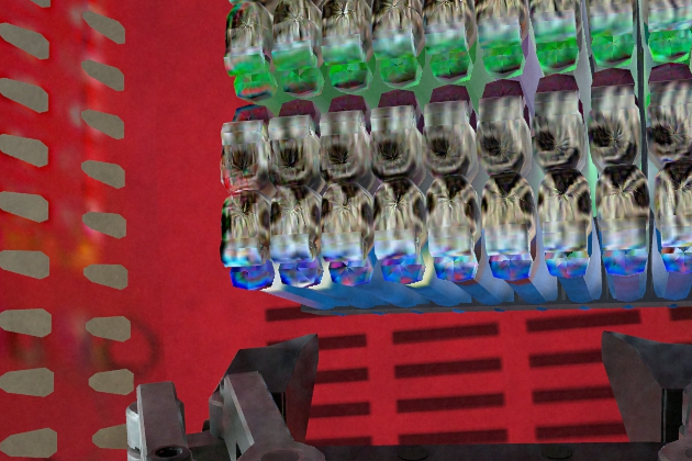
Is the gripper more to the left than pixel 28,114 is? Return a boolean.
False
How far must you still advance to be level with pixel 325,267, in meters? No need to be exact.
0.01 m.
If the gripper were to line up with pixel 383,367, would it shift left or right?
I'm going with left.
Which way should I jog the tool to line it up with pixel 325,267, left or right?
Looks like left.
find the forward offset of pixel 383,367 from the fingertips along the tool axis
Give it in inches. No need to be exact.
3 in or so.
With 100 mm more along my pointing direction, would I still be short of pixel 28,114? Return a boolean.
False
